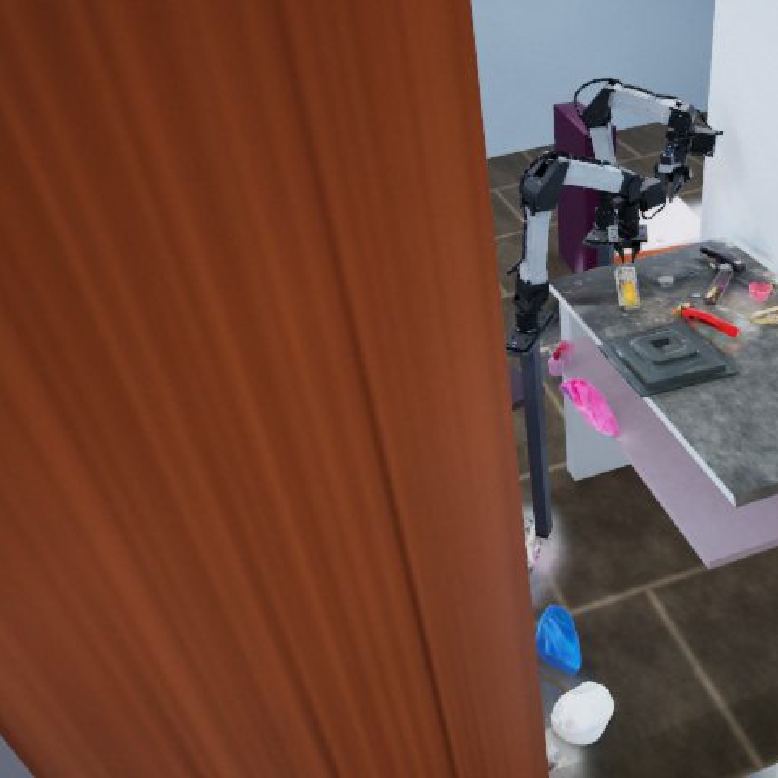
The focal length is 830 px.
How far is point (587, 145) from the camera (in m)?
3.454
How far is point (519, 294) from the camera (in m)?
2.157
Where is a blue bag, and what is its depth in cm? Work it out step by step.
Position in the image: (561, 655)
Opposite edges: (550, 606), (562, 670)
Size in the image = √((562 - 550)² + (670 - 606)²) = 65 px
Real size ≈ 17.8 cm
Depth = focal length × real size / size in the image = 830 × 17.8 / 65 = 227.3 cm
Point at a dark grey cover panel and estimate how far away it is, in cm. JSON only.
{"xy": [655, 363], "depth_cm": 201.0}
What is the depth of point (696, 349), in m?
2.036
